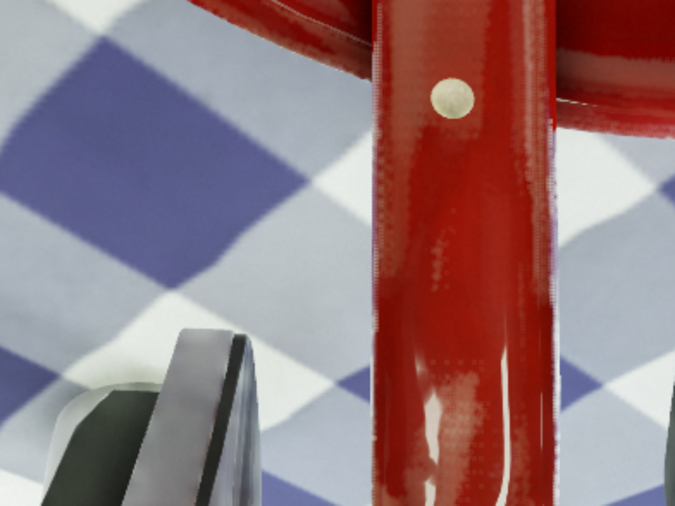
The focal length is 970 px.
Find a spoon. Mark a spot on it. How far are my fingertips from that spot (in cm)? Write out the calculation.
Where the fingertips would meet: at (460, 396), depth ≈ 9.7 cm
Spoon: at (467, 252), depth ≈ 7.7 cm
Ahead = object depth - fingertip depth = 7.7 - 9.7 = -2.0 cm
Right of the fingertips ≈ -0.1 cm
Down from the fingertips ≈ -1.5 cm
Total distance = √(ahead² + right² + down²) = √((-2.0)² + (-0.1)² + (-1.5)²) = 2.5 cm
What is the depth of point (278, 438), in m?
0.226
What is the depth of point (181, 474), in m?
0.069
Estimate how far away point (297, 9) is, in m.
0.078
